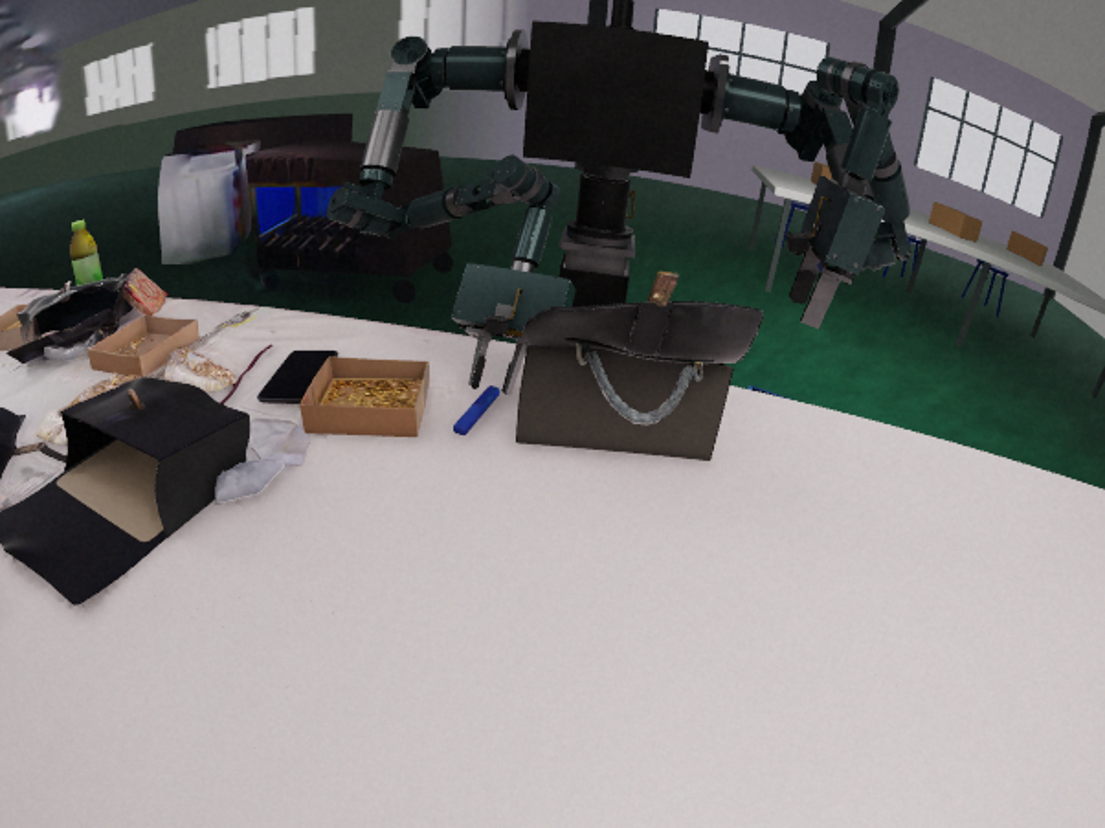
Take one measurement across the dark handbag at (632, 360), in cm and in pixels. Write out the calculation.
Actual span ≈ 23.7 cm
Edges: (525, 351), (733, 370)
Span in pixels = √((733 − 525)² + (370 − 351)²) = 209 px
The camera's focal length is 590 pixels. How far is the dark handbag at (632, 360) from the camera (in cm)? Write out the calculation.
Depth = focal length × actual span ÷ span in pixels = 590 × 23.7 ÷ 209 = 66.9 cm
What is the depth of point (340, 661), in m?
0.455
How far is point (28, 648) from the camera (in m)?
0.407
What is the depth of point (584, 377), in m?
0.656
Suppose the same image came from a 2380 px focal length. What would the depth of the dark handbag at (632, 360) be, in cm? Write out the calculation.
Depth = focal length × actual span ÷ span in pixels = 2380 × 23.7 ÷ 209 = 269.9 cm
